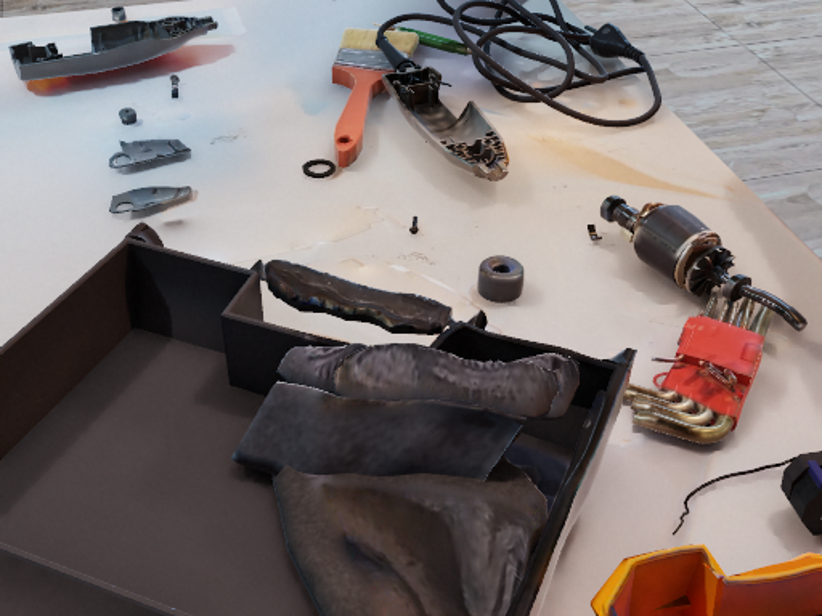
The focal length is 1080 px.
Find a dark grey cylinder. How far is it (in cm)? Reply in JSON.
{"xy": [500, 268], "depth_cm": 63.0}
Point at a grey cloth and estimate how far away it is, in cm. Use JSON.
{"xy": [474, 416], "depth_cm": 47.4}
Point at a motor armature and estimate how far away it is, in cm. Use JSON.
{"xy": [659, 243], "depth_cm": 62.1}
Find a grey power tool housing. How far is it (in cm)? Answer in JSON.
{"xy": [472, 146], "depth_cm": 72.9}
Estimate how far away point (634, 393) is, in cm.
55.3
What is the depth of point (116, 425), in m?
0.532
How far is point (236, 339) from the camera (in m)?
0.534
